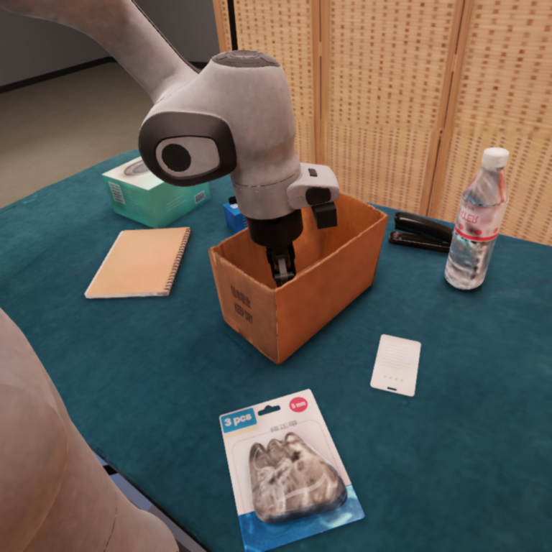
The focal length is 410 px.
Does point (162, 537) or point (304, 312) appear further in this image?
point (304, 312)

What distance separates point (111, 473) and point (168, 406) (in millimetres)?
112

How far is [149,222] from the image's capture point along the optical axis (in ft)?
2.995

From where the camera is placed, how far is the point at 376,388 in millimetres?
546

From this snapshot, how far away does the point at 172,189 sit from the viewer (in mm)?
901

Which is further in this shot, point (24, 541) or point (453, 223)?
point (453, 223)

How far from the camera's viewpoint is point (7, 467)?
0.115 metres

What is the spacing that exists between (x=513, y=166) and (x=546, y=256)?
577 millimetres

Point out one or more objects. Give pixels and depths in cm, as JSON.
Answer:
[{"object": "white card", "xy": [403, 356], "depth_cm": 58.1}, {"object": "black stapler", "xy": [440, 242], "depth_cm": 76.4}, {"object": "brown spiral notebook", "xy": [156, 253], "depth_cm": 82.1}, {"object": "blister pack", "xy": [279, 468], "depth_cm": 44.8}, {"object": "clear water bottle", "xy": [479, 246], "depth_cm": 61.4}]

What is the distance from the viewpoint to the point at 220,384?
0.570m

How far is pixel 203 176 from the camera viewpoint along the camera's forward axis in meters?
0.458

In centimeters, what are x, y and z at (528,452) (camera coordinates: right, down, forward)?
(28.5, 19.9, 46.4)

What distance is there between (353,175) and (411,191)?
265 mm

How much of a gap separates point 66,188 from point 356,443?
101.7 centimetres

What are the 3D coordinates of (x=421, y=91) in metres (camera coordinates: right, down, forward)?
(0.456, -0.577, 1.286)

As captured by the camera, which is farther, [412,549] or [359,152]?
[359,152]

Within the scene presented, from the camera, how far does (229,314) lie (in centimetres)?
63.4

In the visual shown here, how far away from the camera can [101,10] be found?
44.5cm
